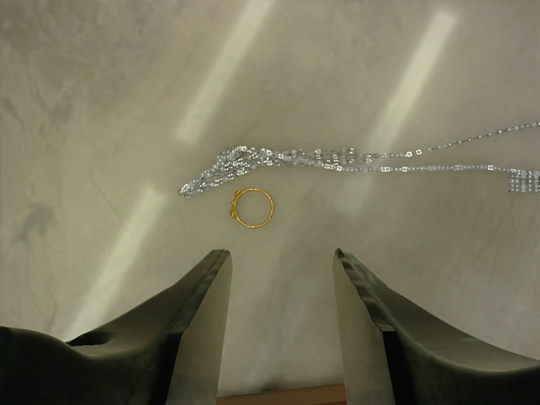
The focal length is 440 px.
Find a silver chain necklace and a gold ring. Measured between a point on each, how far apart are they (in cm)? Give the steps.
Silver chain necklace: at (513, 176), depth ≈ 21.9 cm
Gold ring: at (236, 195), depth ≈ 21.4 cm
Offset in the image plane ≈ 13.8 cm
Depth offset = 21.9 − 21.4 = 0.5 cm
Distance = √(offset in the image plane² + depth offset²) = √(13.8² + 0.5²) = 13.8 cm
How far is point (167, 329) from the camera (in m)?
0.081
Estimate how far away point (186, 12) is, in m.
0.227
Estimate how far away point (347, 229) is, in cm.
21.8
